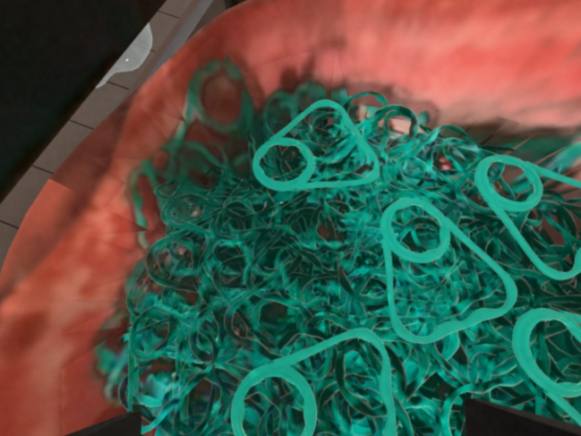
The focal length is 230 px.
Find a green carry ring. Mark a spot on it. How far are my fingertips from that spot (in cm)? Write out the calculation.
Where the fingertips would meet: at (303, 430), depth ≈ 5.9 cm
Green carry ring: at (386, 229), depth ≈ 11.1 cm
Ahead = object depth − fingertip depth = 11.1 − 5.9 = 5.2 cm
Right of the fingertips ≈ 4.2 cm
Down from the fingertips ≈ -5.2 cm
Total distance = √(ahead² + right² + down²) = √(5.2² + 4.2² + (-5.2)²) = 8.5 cm
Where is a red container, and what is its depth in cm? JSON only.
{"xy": [529, 40], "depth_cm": 12.1}
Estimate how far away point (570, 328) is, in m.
0.098
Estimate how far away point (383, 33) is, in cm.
14.8
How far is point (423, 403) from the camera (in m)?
0.105
